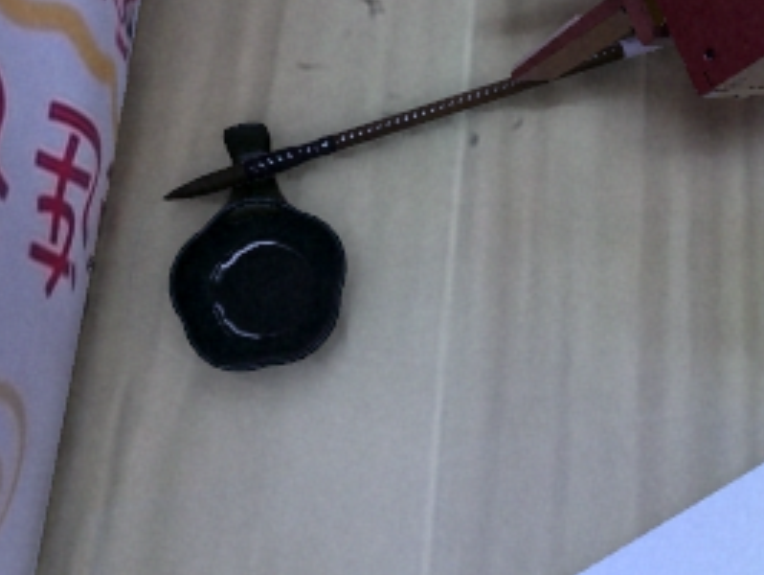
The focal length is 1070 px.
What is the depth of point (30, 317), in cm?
35.8
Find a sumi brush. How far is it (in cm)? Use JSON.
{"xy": [191, 191], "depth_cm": 44.0}
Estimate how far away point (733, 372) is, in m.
0.442
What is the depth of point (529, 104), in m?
0.475
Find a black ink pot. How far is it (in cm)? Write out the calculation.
Pixel: (245, 294)
Edge pixels: (198, 356), (320, 218)
Apparent size = √((320 - 198)² + (356 - 218)²) = 184 px
Physical size ≈ 7.1 cm
Depth = focal length × physical size / apparent size = 1070 × 7.1 / 184 = 41.3 cm
